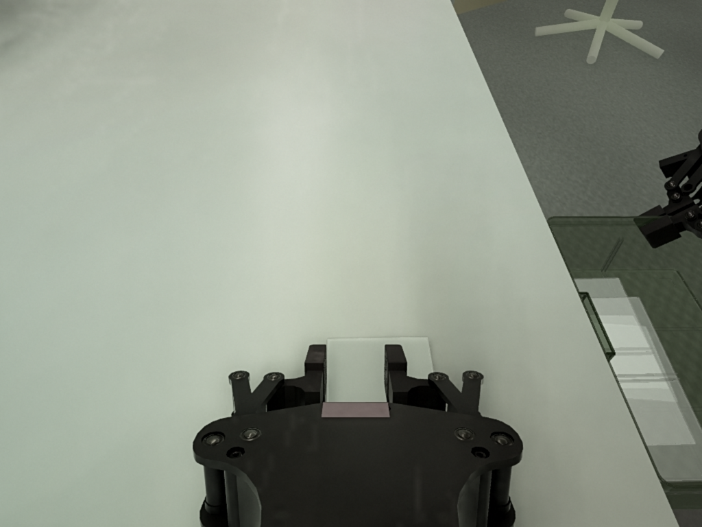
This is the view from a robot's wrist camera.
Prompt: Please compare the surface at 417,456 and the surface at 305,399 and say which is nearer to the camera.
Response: the surface at 417,456

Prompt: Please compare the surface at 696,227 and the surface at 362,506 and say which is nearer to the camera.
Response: the surface at 362,506

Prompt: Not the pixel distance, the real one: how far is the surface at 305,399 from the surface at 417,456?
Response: approximately 5.7 cm

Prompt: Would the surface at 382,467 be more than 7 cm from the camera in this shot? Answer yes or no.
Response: yes

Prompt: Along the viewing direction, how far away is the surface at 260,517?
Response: approximately 10.5 cm

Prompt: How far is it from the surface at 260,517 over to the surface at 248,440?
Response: approximately 2.2 cm

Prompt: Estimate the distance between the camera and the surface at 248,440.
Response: approximately 12.3 cm

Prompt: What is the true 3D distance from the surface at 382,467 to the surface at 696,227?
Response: approximately 25.8 cm

